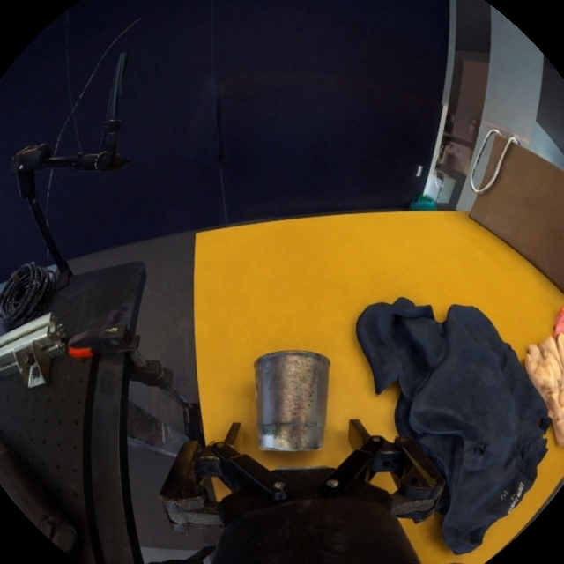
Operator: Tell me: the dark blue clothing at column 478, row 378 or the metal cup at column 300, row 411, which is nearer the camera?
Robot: metal cup
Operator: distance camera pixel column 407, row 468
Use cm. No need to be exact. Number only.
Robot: 10
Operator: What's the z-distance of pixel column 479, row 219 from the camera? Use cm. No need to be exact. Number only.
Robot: 49
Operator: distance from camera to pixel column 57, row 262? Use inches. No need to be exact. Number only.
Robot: 12
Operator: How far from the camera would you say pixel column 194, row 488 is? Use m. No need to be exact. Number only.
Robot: 0.08
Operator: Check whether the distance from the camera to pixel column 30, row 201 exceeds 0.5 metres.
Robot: no
